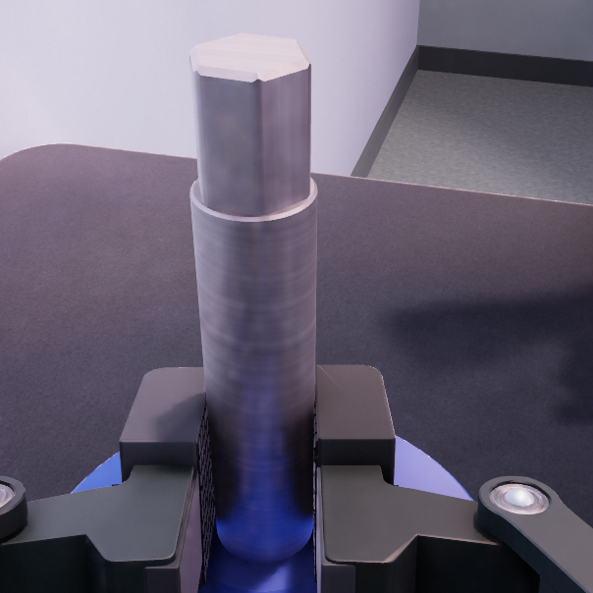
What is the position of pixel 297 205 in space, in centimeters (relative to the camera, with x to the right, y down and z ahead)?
(0.0, -0.8, 7.9)

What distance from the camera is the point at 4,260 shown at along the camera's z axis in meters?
0.53

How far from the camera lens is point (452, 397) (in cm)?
42.4

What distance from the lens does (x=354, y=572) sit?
0.246 feet

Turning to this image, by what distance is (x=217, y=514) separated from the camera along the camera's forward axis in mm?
105

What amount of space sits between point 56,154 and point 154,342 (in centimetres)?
25.7

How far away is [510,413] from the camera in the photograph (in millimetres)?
414

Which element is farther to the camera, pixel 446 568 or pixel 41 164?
pixel 41 164

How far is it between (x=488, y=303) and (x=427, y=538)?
0.42 m

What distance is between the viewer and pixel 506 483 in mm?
81

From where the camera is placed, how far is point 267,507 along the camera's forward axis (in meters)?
0.10

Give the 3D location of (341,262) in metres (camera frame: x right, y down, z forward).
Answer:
(0.027, -0.020, 0.527)

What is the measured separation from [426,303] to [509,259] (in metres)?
0.07

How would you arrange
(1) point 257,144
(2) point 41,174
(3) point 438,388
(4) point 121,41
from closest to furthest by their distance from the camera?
(1) point 257,144 → (3) point 438,388 → (2) point 41,174 → (4) point 121,41

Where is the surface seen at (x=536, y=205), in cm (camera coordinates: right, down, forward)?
(16.0, -6.1, 58.4)

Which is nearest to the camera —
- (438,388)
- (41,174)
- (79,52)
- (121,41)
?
(438,388)

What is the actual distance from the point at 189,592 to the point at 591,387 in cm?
38.0

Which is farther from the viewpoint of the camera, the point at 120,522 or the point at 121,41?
the point at 121,41

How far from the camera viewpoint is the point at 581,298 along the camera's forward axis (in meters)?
0.49

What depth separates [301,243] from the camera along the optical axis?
81mm

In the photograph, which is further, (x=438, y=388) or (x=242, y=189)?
(x=438, y=388)

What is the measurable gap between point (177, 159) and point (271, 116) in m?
0.59

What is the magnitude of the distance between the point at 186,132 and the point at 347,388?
0.98 m
